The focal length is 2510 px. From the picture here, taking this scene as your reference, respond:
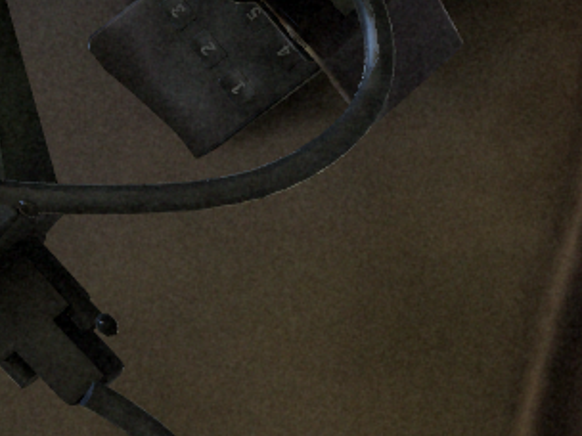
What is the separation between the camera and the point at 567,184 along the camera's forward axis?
2.123 ft

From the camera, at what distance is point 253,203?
2.091 ft

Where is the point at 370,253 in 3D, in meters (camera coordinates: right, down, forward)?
(0.020, 0.009, 0.639)

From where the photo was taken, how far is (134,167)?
25.05 inches

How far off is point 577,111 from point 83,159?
12.8cm

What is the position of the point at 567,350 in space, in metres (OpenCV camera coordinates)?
(0.071, 0.034, 0.642)

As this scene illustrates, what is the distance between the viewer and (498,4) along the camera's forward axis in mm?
653

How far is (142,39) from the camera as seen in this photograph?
2.103ft

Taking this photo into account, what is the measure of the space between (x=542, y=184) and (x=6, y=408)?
14.8cm

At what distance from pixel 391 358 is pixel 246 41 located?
89mm

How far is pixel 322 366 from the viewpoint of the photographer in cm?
63.5

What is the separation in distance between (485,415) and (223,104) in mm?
104

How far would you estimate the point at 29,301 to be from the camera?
1.399ft

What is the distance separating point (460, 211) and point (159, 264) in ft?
0.26

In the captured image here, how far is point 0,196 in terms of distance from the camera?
1.363ft

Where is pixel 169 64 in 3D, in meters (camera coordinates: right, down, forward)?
(-0.031, -0.039, 0.640)

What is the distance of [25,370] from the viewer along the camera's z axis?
1.408 ft

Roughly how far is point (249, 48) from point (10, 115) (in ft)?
0.72
